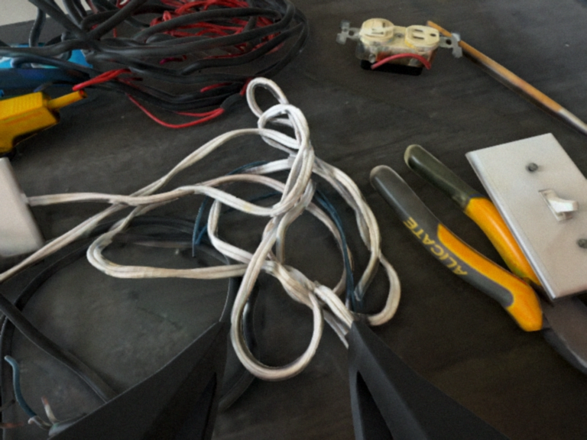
<question>In this picture, how far from the camera is the white switch cover plate @ <561, 243>?</question>
<answer>About 0.221m</answer>
<question>I'd like to know which is nearer the camera: the black cable coil @ <81, 36> or the point at <254, 337>.</question>
<answer>The point at <254, 337></answer>
<question>What's the camera's distance to the point at <92, 37>?</question>
<answer>About 0.270m</answer>
<question>Say the depth of the point at <237, 397>.</question>
<answer>About 0.206m</answer>
<question>How far from the white switch cover plate @ <561, 243> is the black cable coil @ <81, 36>?</question>
<answer>About 0.376m</answer>
<question>Kindly provide the distance between the point at <237, 397> and the point at <368, 56>.</question>
<answer>About 0.290m</answer>
<question>Which has the larger depth value, the point at <368, 56> or the point at <464, 189>?</question>
<answer>The point at <368, 56></answer>
<question>Measure the straight-line distance from the point at <254, 337> to the point at <464, 189>.</question>
<answer>About 0.180m</answer>
